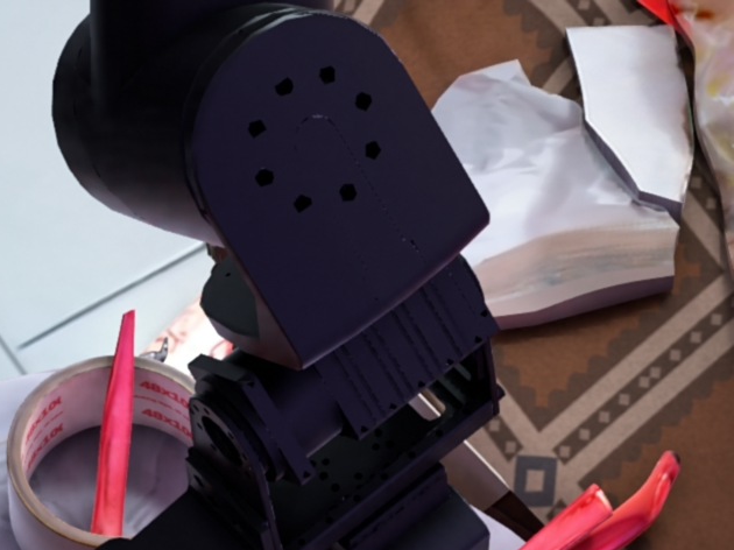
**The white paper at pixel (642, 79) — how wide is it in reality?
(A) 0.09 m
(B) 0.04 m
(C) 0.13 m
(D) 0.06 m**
(B)

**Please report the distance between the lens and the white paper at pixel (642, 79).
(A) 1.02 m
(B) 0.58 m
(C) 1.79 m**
(C)

